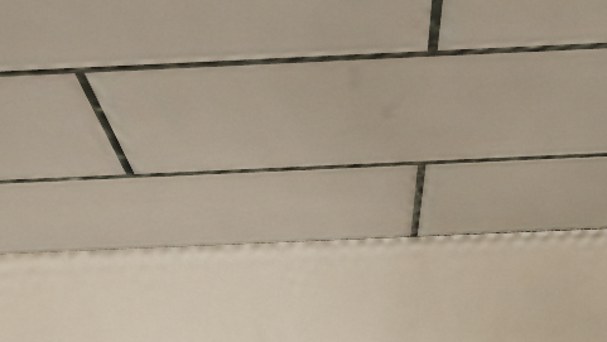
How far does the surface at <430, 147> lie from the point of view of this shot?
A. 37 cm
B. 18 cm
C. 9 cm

B

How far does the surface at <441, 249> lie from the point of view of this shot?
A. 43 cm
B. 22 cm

B

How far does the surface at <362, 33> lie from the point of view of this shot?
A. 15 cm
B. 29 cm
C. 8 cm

A

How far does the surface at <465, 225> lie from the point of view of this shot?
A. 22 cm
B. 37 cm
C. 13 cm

A

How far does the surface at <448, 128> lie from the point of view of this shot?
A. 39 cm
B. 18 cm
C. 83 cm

B

